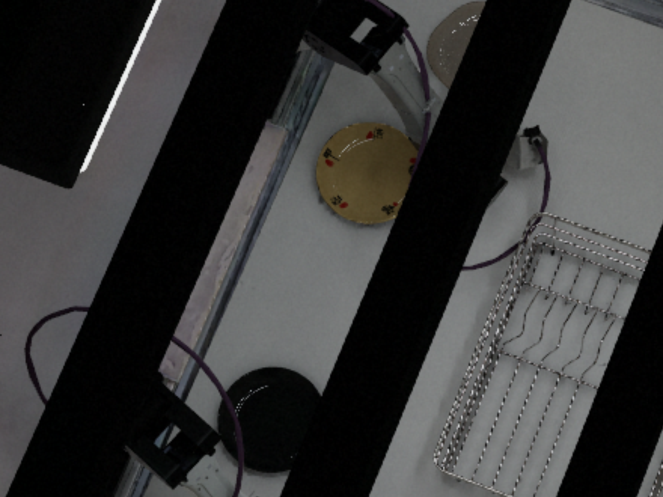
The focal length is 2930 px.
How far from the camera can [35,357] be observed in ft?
13.765

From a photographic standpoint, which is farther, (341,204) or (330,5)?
(341,204)

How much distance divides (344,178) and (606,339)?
1.469ft

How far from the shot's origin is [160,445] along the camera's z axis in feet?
13.690

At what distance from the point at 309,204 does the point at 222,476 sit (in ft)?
1.932

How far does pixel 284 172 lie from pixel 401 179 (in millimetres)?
175

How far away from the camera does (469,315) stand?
4183 mm

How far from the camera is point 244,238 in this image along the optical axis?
4258 mm

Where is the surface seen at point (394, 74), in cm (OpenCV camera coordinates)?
(8.3, -23.2, 391.3)

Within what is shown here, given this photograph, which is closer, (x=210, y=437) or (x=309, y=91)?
(x=210, y=437)

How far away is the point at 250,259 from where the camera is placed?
4228 millimetres

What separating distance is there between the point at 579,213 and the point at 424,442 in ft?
1.330

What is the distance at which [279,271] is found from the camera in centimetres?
422.0

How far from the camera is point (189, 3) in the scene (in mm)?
4344

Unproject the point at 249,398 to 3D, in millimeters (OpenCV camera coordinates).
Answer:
(-117, 213, 4161)

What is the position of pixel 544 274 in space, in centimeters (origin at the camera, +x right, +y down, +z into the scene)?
(30.5, 3.8, 419.5)

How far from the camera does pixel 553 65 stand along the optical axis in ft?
14.081

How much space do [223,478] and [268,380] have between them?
384 mm

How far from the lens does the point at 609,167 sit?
4.239m

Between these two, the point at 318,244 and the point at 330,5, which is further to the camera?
the point at 318,244

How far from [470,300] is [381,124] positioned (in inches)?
11.54
